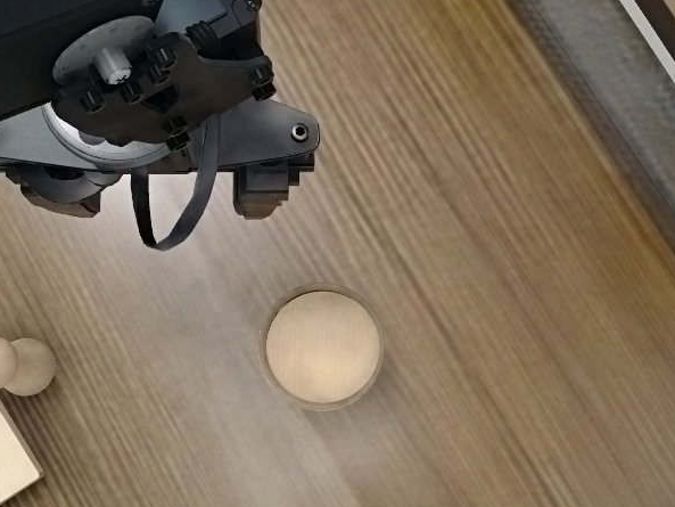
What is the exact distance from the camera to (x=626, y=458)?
420 mm

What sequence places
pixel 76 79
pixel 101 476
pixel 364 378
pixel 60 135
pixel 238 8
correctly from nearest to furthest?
pixel 76 79, pixel 238 8, pixel 60 135, pixel 364 378, pixel 101 476

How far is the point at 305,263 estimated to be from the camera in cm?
42.5

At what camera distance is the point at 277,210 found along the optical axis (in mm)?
428

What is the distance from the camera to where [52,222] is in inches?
16.60

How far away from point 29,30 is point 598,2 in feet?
1.146

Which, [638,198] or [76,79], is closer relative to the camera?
[76,79]

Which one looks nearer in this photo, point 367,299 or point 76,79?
point 76,79

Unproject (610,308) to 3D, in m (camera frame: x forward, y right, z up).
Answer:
(0.429, 0.121, -0.024)

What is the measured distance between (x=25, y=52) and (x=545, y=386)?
0.311m

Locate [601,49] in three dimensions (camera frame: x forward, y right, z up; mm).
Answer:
(446, 122, 94)

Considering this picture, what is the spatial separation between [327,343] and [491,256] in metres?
0.117

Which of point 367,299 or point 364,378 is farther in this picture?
point 367,299

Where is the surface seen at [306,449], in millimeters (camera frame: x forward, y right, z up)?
(413, -13, -84)

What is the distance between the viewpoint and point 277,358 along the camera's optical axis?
0.350 metres

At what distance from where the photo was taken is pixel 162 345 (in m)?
0.417

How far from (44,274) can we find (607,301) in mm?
247

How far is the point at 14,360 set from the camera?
0.360 m

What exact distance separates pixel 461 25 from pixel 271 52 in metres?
0.088

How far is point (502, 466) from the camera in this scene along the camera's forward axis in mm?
417

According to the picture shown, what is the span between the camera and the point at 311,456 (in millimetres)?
413

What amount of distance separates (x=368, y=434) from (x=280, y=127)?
0.576 feet

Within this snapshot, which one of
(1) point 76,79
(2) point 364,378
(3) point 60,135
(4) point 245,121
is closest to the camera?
(1) point 76,79
